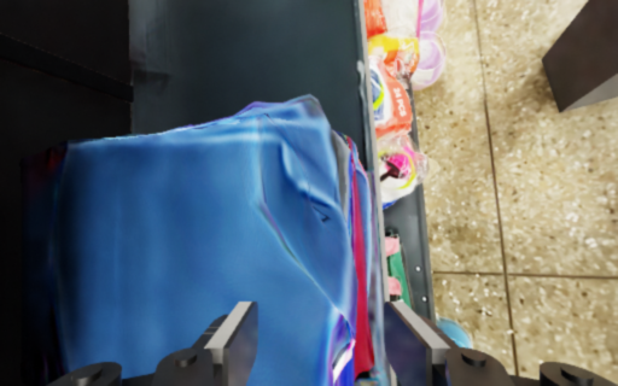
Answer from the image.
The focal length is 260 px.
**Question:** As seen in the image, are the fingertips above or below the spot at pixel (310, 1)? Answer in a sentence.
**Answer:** The fingertips appear below the spot at pixel (310, 1) in the image.

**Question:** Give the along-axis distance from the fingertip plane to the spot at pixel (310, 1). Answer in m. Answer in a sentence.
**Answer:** Looking down the gripper's axis, the fingertips are behind the spot at pixel (310, 1) by 0.20m.

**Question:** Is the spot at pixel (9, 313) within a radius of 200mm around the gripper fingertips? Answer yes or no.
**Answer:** No

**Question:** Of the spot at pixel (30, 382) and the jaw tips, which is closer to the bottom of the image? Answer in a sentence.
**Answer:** The spot at pixel (30, 382) is closer to the bottom edge than the jaw tips.

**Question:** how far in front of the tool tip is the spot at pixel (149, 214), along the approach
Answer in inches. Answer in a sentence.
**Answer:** To be level with the spot at pixel (149, 214), the gripper must still advance 3in.

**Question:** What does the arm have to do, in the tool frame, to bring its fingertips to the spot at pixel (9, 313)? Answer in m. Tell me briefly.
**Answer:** You'd move 0.36m left, 0.08m down and 0.21m forward.

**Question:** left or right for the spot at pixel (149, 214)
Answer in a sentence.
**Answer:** Measured against the claw, the spot at pixel (149, 214) lies left.

